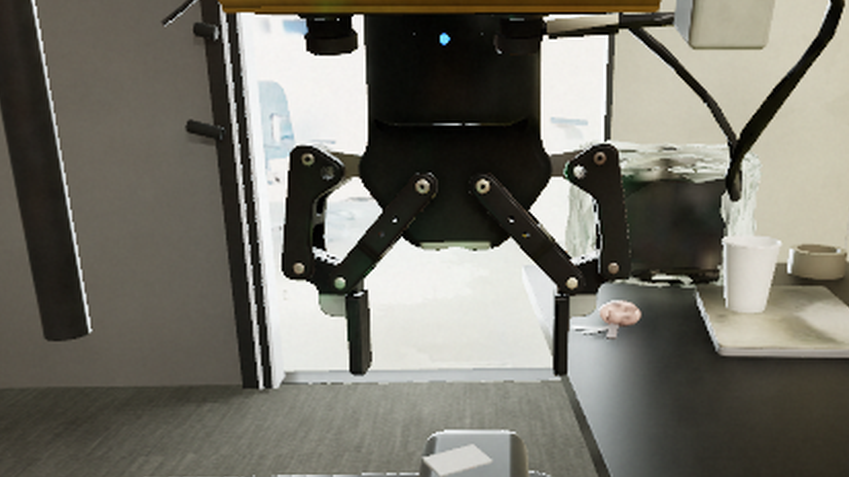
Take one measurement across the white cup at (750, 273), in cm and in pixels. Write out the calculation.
Physical span: about 6.7 cm
Endpoints: (723, 273), (772, 273)
Span in pixels = 772 - 723 = 49 px
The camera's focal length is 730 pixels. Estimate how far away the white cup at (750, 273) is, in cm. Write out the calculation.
Depth = focal length * physical span / span in pixels = 730 * 6.7 / 49 = 99.8 cm
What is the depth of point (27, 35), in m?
0.564
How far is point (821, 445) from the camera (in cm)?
71.5
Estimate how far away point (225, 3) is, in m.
0.220
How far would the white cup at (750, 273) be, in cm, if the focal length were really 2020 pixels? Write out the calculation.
Depth = focal length * physical span / span in pixels = 2020 * 6.7 / 49 = 276.2 cm
